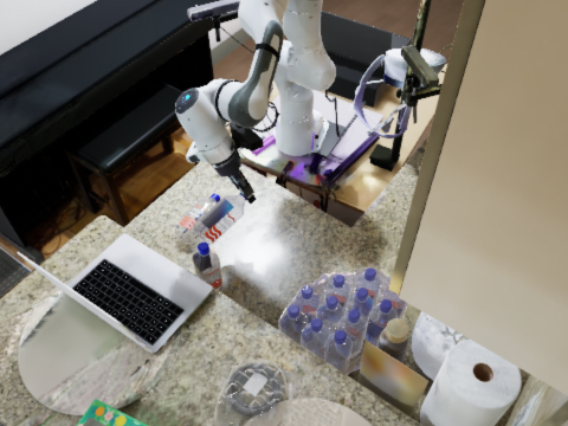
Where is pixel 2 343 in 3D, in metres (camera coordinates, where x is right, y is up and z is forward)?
(-0.669, -0.311, 1.347)

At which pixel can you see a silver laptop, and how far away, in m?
(105, 286), 1.426 m

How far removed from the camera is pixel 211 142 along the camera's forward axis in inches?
53.93

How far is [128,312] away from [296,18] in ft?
3.019

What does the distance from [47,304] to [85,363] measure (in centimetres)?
20.3

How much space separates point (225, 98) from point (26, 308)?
2.353 feet

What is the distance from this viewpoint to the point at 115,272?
145.3cm

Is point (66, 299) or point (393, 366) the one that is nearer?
point (393, 366)

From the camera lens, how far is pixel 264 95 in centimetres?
132.8

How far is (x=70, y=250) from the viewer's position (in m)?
1.520

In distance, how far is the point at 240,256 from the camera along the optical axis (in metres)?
1.647

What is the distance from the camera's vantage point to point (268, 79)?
1.336 meters

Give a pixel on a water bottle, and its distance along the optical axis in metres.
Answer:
[217,215], 1.512 metres

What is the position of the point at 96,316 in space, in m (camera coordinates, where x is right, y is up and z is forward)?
(-0.459, -0.254, 1.385)

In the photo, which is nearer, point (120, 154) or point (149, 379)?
point (149, 379)

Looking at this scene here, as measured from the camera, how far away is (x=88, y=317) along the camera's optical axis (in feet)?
4.537

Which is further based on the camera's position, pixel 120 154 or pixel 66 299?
pixel 120 154

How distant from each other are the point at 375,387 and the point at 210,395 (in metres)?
0.382

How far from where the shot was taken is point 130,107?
2.660 meters
